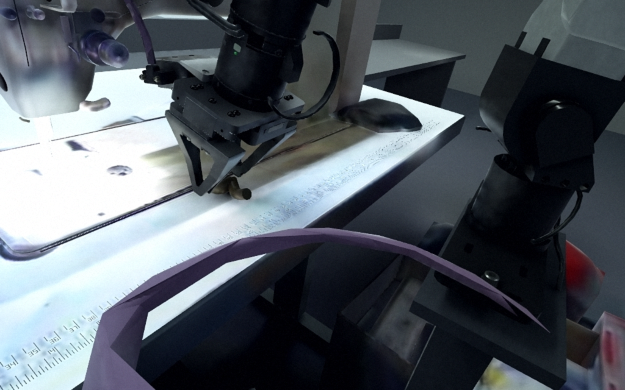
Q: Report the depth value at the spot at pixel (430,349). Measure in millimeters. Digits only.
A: 376
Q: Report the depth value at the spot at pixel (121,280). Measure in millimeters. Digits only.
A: 247
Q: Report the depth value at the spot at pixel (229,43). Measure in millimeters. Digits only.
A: 258
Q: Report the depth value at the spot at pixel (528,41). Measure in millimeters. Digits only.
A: 249
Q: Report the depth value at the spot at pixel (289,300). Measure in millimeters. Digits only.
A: 1100
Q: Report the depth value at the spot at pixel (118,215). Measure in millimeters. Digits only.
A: 307
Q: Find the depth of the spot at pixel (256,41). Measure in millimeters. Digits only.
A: 259
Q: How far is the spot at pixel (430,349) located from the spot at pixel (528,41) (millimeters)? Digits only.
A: 298
